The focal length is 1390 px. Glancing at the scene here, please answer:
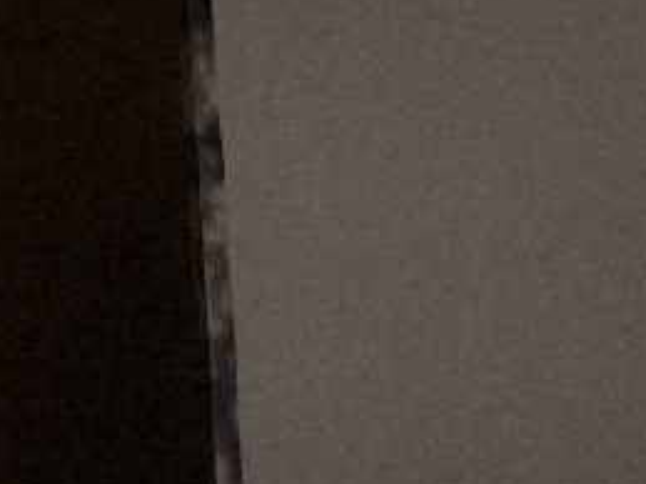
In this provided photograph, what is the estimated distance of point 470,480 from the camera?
32.1 cm

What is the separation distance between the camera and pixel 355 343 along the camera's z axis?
0.32m

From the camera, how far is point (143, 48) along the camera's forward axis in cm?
14.6

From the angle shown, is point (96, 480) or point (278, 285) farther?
point (278, 285)

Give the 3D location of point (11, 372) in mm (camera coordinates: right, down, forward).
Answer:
(-39, 16, 175)

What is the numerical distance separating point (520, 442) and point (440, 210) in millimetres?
57

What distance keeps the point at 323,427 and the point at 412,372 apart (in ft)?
0.08

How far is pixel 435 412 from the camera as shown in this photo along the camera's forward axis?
12.67 inches

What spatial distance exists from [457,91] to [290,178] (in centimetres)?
5.0

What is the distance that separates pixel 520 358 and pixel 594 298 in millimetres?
26

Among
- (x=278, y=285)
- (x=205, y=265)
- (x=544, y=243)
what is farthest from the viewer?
(x=544, y=243)

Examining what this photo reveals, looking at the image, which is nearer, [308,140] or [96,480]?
[96,480]

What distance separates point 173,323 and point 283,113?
0.624 feet

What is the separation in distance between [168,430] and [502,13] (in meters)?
0.23

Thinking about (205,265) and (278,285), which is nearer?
(205,265)

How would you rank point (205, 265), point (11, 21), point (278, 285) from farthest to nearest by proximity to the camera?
point (278, 285), point (11, 21), point (205, 265)

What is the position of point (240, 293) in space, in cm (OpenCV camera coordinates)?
(-1.9, 1.1, 31.3)

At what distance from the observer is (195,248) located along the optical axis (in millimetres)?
134

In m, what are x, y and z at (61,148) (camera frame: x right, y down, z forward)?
(-0.031, -0.011, 0.164)

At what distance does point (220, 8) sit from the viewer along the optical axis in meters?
0.33

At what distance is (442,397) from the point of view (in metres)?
0.32

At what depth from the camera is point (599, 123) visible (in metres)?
0.35

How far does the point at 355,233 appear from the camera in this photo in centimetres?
32.4
